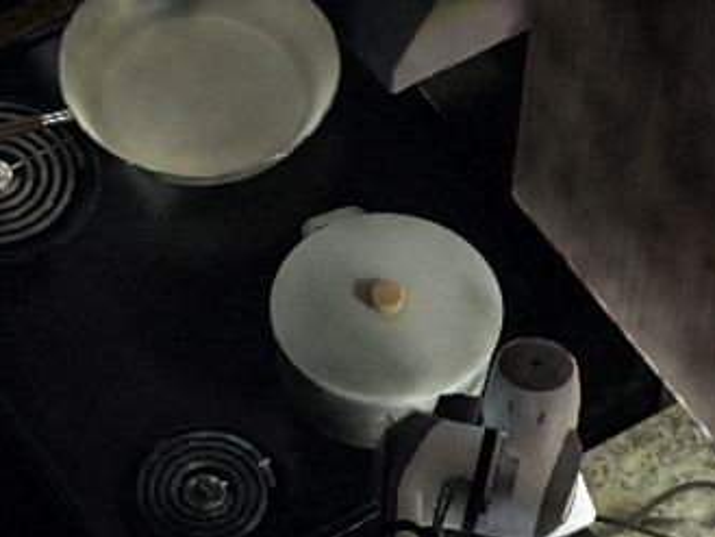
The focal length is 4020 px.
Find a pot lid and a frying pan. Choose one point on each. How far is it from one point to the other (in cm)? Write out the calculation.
Pot lid: at (403, 327), depth: about 421.1 cm
Frying pan: at (148, 96), depth: about 453.0 cm
Difference in the image plane: about 38.1 cm
Depth difference = 453.0 - 421.1 = 31.9 cm
Straight-line distance = sqrt(difference in the image plane^2 + depth difference^2) = sqrt(38.1^2 + 31.9^2) = 49.7 cm
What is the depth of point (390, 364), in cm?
418.7
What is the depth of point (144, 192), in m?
4.479
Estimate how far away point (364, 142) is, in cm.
451.2
